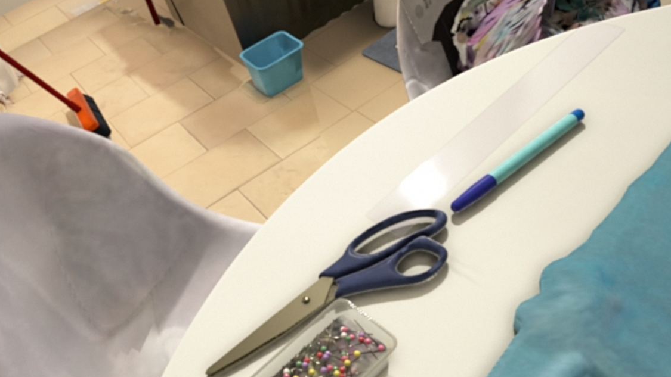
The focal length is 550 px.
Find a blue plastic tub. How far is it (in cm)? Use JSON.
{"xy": [275, 56], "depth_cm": 190.8}
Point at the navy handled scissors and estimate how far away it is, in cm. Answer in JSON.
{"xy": [367, 276], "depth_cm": 37.6}
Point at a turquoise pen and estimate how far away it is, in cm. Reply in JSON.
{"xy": [509, 164], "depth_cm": 41.4}
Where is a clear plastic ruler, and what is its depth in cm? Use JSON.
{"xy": [481, 138], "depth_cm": 44.9}
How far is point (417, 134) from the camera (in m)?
0.470
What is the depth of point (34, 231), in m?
0.668
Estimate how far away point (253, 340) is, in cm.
36.8
